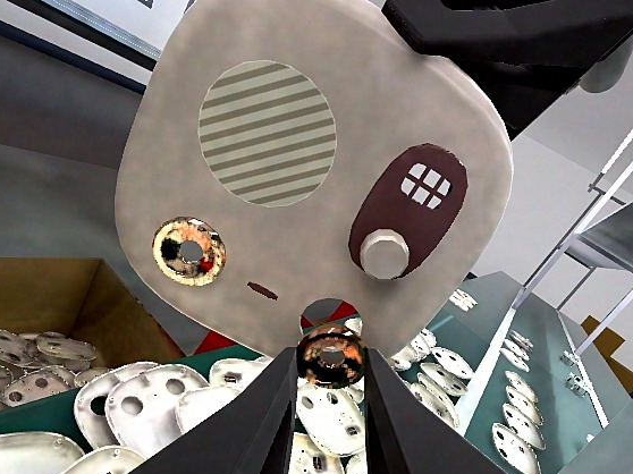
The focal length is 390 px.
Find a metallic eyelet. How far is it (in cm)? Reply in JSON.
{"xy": [325, 339], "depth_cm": 10.7}
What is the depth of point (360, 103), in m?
0.100
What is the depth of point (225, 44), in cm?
9.5
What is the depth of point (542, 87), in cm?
13.2
